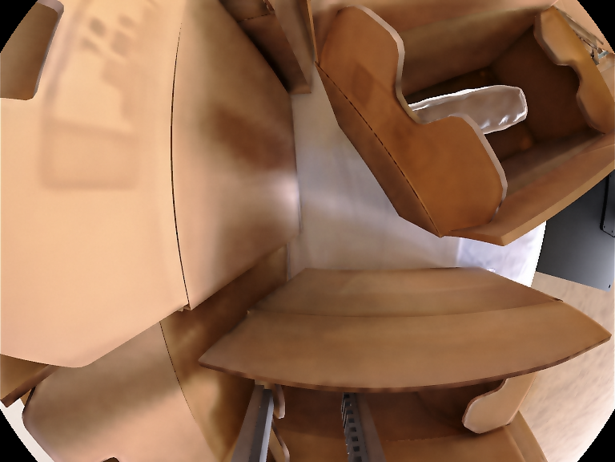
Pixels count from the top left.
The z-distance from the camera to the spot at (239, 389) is 124 mm.
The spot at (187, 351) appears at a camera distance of 84 mm.
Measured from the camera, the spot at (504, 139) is 166 mm away.
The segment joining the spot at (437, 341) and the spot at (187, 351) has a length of 98 mm.
